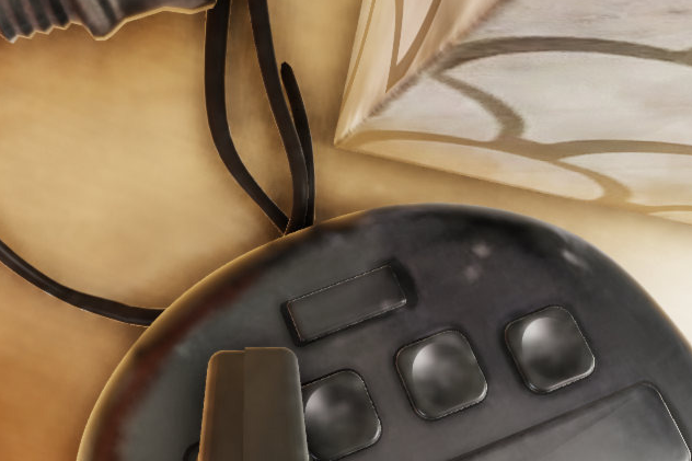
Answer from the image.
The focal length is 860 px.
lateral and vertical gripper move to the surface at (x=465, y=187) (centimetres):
right 4.0 and up 1.4
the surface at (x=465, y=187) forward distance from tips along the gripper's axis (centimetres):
5.7
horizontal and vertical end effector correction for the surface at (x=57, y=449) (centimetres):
left 3.3 and down 2.6
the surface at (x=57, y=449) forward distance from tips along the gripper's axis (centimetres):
3.3
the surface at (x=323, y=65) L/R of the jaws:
right
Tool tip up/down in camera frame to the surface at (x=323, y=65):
up
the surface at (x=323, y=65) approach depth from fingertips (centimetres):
6.3
